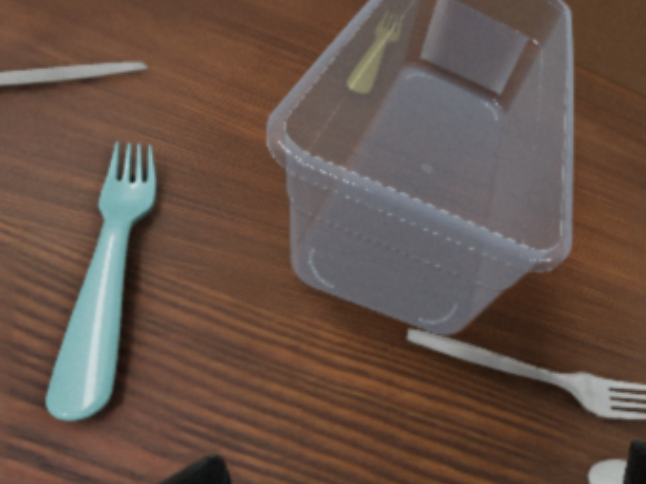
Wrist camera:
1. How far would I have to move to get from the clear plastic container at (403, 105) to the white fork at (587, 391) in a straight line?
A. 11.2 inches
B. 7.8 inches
A
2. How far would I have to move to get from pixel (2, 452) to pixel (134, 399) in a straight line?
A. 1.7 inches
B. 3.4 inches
A
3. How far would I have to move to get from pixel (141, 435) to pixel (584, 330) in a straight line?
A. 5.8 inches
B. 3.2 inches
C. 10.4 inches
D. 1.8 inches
C
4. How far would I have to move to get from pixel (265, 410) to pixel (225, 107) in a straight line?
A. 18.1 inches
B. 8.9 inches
B
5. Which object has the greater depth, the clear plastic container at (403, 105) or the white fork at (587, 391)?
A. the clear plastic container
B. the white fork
A
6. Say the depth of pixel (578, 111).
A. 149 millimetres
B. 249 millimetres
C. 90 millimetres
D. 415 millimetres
D
